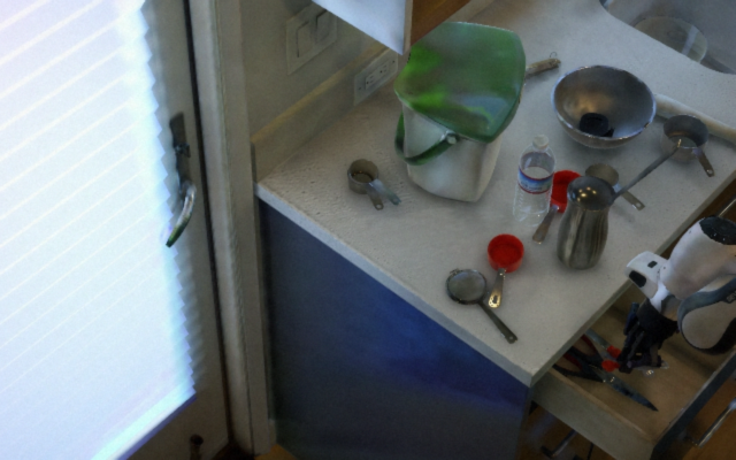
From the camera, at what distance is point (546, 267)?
7.802ft

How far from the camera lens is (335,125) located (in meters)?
2.591

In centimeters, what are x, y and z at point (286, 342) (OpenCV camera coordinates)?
(-16.8, 23.3, 283.7)

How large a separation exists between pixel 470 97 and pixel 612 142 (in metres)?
0.337

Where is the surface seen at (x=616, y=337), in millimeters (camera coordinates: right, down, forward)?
(450, 194, 2473)

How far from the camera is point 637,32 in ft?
9.134

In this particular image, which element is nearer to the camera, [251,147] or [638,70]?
[251,147]

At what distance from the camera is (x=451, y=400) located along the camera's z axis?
2509 millimetres

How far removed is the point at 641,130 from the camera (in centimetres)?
249.2

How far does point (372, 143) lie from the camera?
8.411 feet

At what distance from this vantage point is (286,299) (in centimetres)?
272.3

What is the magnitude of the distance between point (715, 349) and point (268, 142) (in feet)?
2.875

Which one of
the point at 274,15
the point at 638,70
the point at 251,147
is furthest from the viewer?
the point at 638,70

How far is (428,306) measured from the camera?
2.326m

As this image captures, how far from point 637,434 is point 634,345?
14.5 cm

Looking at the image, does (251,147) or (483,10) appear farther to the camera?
(483,10)

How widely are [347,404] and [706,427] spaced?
0.765 meters
